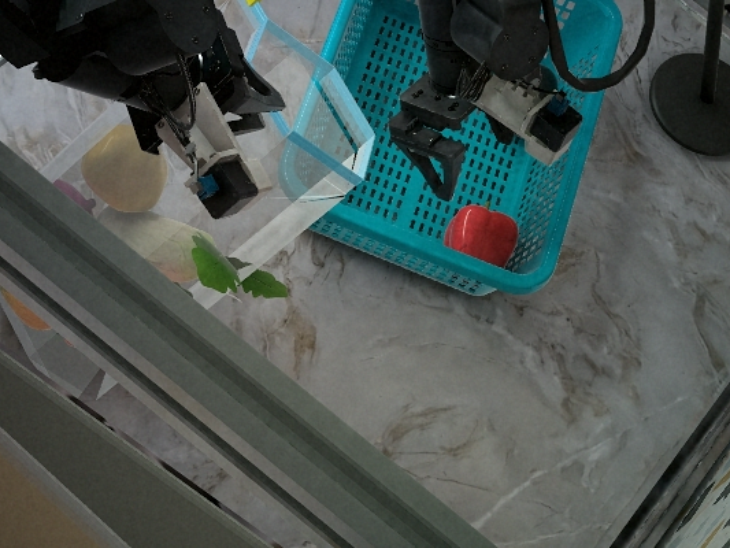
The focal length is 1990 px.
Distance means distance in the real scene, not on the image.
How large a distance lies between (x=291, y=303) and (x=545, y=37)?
37.0 centimetres

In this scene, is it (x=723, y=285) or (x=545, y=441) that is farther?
(x=723, y=285)

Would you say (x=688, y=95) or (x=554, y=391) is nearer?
(x=554, y=391)

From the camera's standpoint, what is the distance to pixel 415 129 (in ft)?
5.538

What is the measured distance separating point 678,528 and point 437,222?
36.0 cm

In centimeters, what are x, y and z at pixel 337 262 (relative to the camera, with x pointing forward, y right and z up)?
(183.3, -2.5, 1.1)

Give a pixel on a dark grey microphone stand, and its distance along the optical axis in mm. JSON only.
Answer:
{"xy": [681, 88], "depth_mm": 2016}

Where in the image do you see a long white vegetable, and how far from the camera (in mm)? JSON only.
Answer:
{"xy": [210, 271], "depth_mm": 1560}

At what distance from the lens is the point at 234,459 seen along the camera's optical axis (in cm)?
68.4

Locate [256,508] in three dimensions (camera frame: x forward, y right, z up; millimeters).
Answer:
(1700, -92, -200)

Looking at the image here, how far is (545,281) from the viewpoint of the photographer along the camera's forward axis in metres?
1.758

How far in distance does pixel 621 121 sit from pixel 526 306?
9.76 inches

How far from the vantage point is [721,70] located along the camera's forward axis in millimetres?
2043

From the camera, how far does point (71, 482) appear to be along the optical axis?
0.692 m

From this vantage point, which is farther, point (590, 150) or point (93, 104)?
point (590, 150)

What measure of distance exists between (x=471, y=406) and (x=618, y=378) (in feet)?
0.498

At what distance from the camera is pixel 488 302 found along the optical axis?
185.7 centimetres

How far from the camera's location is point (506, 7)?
5.077 ft

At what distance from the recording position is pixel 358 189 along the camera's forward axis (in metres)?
1.868
